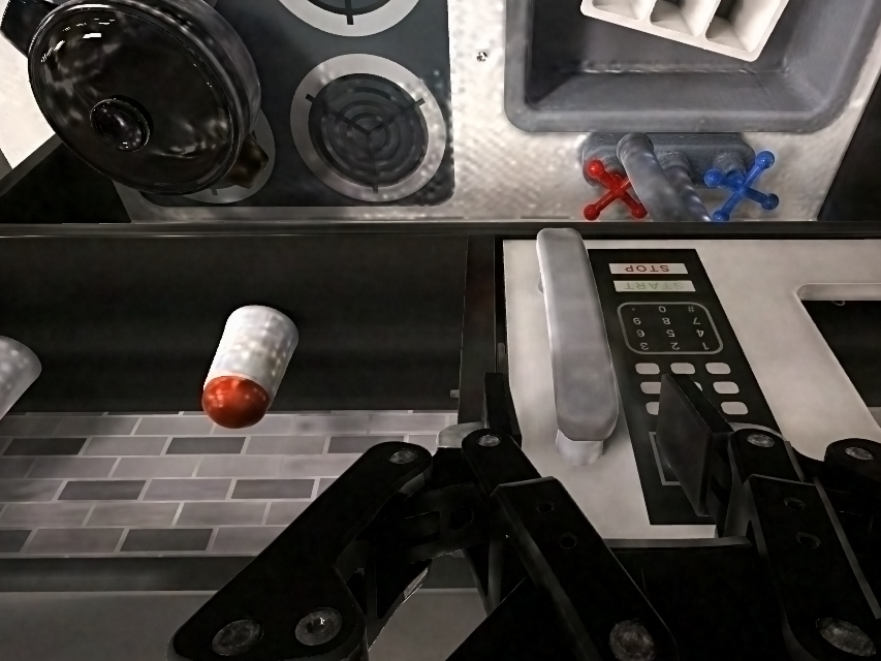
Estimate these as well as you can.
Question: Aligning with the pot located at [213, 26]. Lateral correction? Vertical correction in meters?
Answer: 0.195 m to the left; 0.140 m up

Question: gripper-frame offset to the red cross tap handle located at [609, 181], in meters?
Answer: 0.064 m to the right; 0.045 m up; 0.268 m forward

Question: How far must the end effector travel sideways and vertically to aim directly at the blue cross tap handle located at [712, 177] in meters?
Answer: 0.135 m to the right; 0.048 m up

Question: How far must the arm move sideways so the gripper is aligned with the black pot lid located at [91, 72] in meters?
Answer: 0.253 m to the left

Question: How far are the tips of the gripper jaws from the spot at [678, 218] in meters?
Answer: 0.177 m

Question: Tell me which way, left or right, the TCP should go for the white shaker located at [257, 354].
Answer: Left

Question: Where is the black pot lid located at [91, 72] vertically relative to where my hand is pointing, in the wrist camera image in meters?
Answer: 0.109 m up

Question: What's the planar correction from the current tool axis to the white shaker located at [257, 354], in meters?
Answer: 0.131 m to the left; 0.022 m down

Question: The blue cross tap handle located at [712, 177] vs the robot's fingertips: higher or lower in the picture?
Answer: Higher

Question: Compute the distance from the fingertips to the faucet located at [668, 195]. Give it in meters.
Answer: 0.182 m

